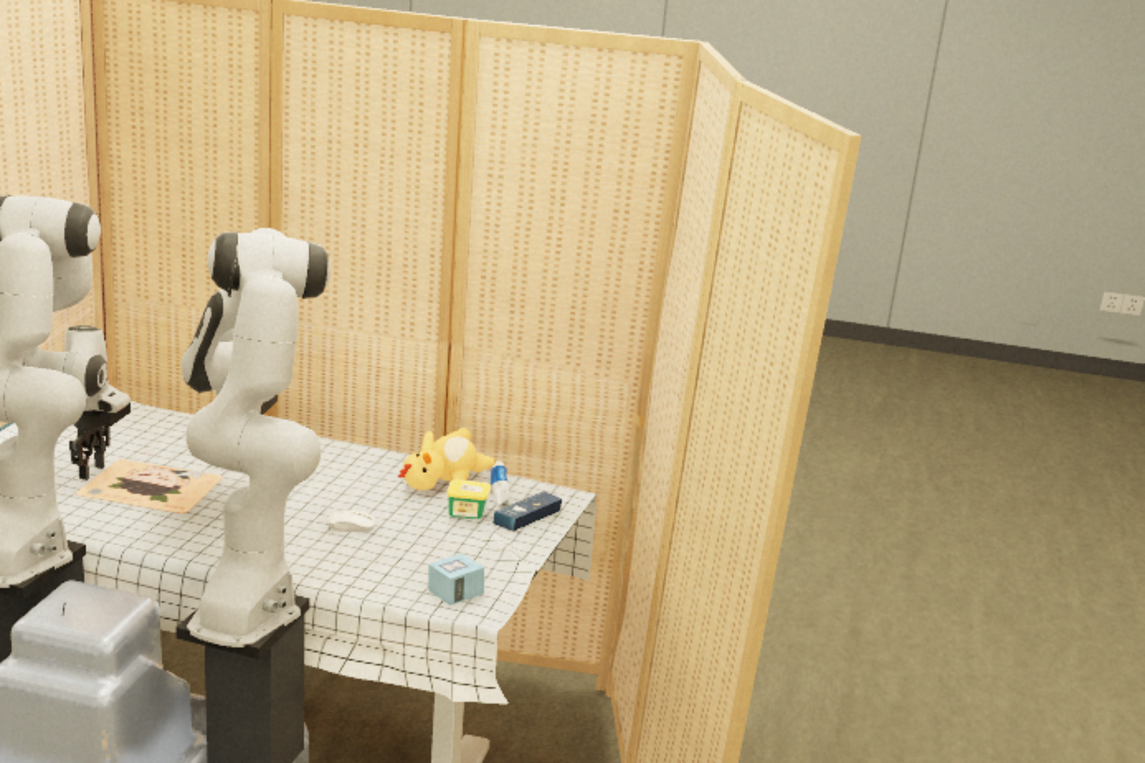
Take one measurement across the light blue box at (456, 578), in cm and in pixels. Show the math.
Real span ≈ 11.8 cm
Edges: (428, 588), (483, 569)
Span in pixels = √((483 − 428)² + (588 − 569)²) = 58 px
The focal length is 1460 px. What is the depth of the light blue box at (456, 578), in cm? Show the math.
Depth = focal length × real span / span in pixels = 1460 × 11.8 / 58 = 297.0 cm
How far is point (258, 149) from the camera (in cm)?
360.0
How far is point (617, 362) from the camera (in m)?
3.59
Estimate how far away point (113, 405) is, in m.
3.15
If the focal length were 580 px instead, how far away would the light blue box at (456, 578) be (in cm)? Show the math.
Depth = focal length × real span / span in pixels = 580 × 11.8 / 58 = 118.0 cm
